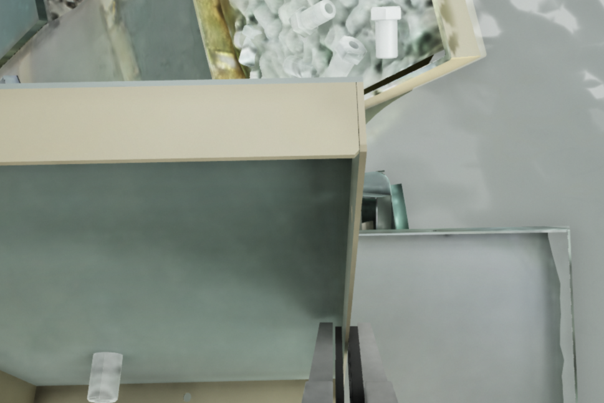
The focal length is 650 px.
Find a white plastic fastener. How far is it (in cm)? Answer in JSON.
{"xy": [385, 32], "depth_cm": 32.2}
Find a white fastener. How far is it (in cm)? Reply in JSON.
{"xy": [343, 60], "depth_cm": 33.5}
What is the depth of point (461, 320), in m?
0.339
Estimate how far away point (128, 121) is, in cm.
9.4
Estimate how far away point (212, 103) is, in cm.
9.6
